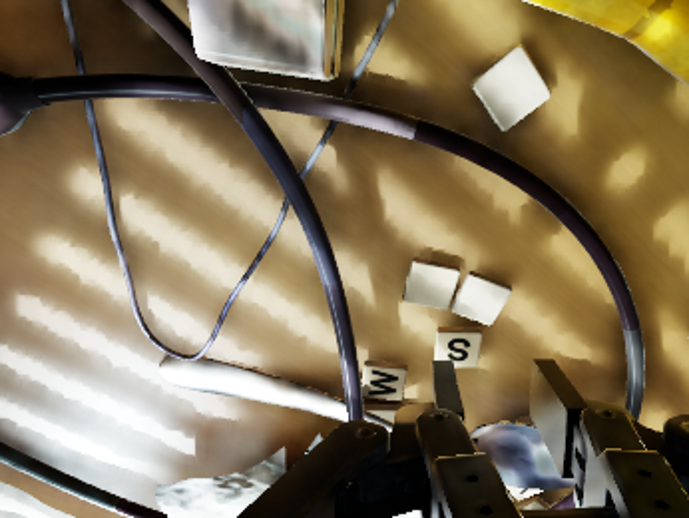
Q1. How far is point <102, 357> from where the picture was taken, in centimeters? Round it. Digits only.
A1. 22

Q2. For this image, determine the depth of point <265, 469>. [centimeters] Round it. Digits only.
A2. 22

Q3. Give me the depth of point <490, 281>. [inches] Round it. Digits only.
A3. 7

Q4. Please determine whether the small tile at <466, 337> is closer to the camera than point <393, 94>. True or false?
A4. False

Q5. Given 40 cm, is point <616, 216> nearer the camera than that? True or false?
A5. True

